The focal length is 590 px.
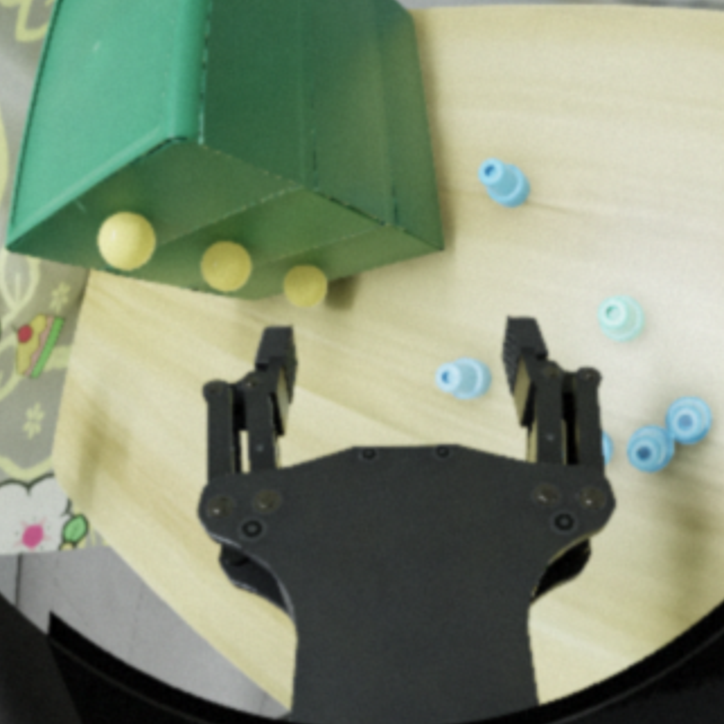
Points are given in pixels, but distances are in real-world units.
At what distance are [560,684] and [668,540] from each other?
0.391ft

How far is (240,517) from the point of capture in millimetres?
120

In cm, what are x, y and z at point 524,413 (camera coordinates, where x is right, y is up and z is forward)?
(4.5, -1.5, 15.8)

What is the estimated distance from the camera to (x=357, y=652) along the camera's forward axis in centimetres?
9.8

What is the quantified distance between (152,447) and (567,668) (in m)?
0.441

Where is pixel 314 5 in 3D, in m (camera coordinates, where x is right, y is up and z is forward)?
(-0.029, 0.208, 0.299)

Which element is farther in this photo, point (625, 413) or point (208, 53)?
point (625, 413)

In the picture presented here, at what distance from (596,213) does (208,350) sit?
0.362 metres

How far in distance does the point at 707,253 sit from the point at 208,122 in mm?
278

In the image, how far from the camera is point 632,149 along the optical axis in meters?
0.323

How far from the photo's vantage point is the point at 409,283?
1.362 feet

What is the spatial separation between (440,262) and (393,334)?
62mm

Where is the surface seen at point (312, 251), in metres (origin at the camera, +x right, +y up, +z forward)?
(-0.033, 0.073, 0.381)

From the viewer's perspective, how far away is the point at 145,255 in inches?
11.46

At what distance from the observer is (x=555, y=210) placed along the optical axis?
0.353m

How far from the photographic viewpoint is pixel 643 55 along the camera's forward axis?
0.316 meters

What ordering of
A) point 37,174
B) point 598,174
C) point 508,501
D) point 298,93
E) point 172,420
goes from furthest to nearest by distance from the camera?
point 172,420
point 598,174
point 37,174
point 298,93
point 508,501

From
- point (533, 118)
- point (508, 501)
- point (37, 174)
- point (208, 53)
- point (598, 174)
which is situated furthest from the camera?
point (533, 118)

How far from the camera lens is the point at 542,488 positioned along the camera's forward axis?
0.400 feet

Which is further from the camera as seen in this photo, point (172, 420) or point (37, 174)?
point (172, 420)

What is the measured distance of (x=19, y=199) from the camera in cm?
31.5

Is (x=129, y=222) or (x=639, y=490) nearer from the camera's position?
(x=129, y=222)

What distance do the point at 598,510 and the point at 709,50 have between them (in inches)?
13.06
